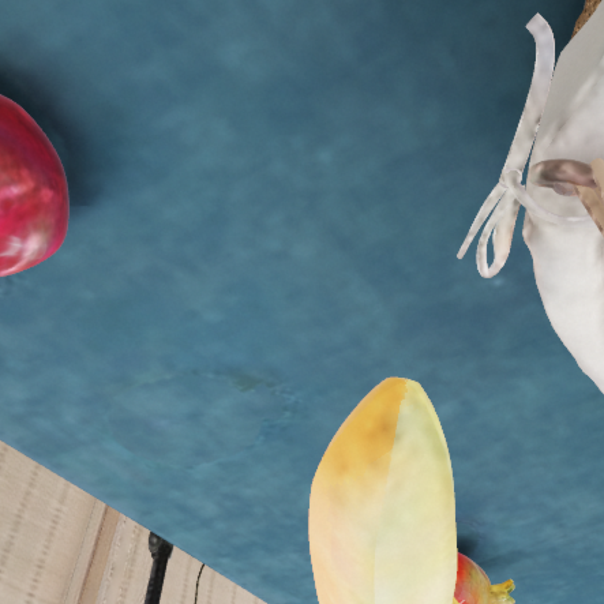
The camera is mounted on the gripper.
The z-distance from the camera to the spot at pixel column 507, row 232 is 24 cm.
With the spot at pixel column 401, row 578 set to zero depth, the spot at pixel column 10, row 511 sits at 94 cm.
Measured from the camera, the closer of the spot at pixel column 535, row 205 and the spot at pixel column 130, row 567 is the spot at pixel column 535, row 205.
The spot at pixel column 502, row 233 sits 24 cm from the camera.
